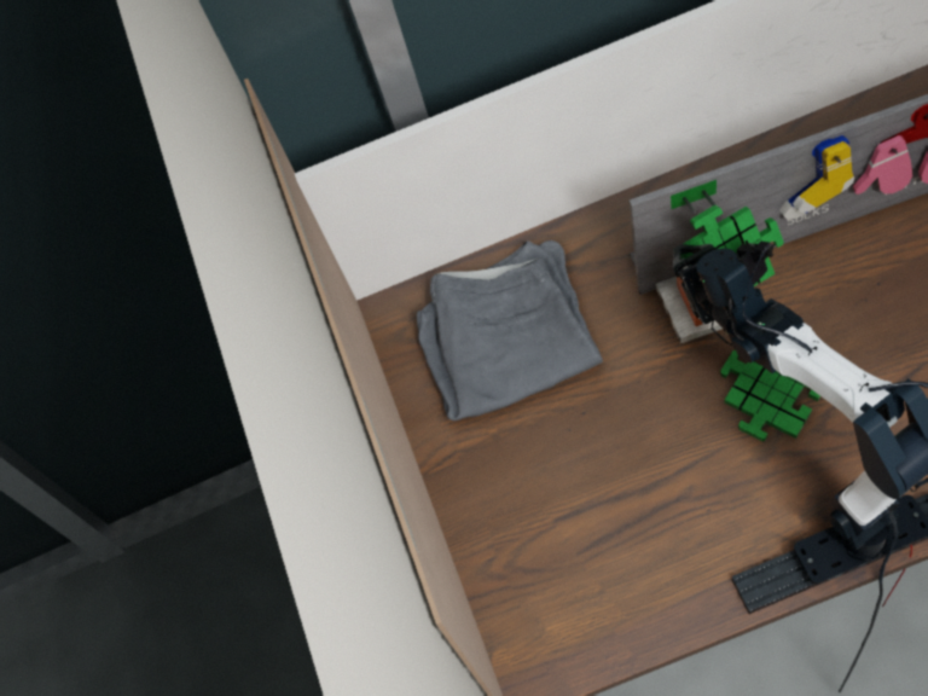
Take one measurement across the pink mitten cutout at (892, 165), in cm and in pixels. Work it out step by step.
Real size: about 7.0 cm
Edge pixels: (868, 176), (909, 158)
Size in pixels = sqrt((909 - 868)^2 + (176 - 158)^2) = 45 px
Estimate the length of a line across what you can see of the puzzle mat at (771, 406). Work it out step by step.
Real size: about 13.0 cm
Edge pixels: (732, 387), (804, 423)
Size in pixels = sqrt((804 - 732)^2 + (423 - 387)^2) = 80 px
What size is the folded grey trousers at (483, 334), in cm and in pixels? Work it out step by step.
Real size: about 28.3 cm
Edge pixels: (425, 356), (577, 301)
Size in pixels = sqrt((577 - 425)^2 + (356 - 301)^2) = 162 px
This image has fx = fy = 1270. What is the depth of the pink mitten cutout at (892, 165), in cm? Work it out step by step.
Depth = focal length * real size / size in pixels = 1270 * 7.0 / 45 = 197.6 cm
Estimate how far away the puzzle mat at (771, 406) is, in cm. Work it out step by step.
Depth = focal length * real size / size in pixels = 1270 * 13.0 / 80 = 206.4 cm
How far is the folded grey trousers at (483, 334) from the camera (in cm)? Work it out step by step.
Depth = focal length * real size / size in pixels = 1270 * 28.3 / 162 = 221.9 cm
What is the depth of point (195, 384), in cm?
262.9
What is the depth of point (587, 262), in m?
2.276
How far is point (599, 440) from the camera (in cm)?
211.8
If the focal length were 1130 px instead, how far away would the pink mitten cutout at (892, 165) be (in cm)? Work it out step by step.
Depth = focal length * real size / size in pixels = 1130 * 7.0 / 45 = 175.8 cm
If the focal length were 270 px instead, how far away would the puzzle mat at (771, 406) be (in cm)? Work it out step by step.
Depth = focal length * real size / size in pixels = 270 * 13.0 / 80 = 43.9 cm
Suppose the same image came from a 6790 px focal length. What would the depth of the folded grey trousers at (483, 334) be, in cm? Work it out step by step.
Depth = focal length * real size / size in pixels = 6790 * 28.3 / 162 = 1186.2 cm
